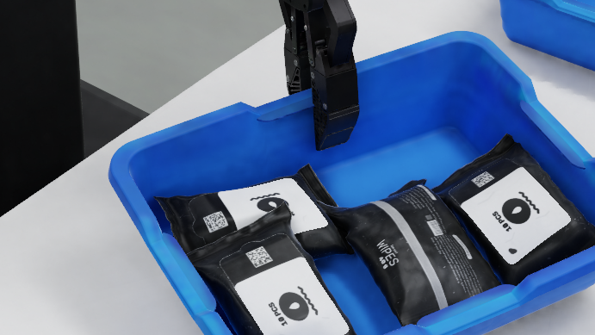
estimated depth of the point at column 549, row 212	1.028 metres
direct distance the point at column 364, row 214–the point at column 96, row 160	0.248 metres
sensor-to-point at column 41, row 266 distance	1.070 metres
farther target (the point at column 71, row 58, the point at column 96, row 160)	The point at column 71, row 58
lens-to-point at column 364, row 214 distance	1.041 metres
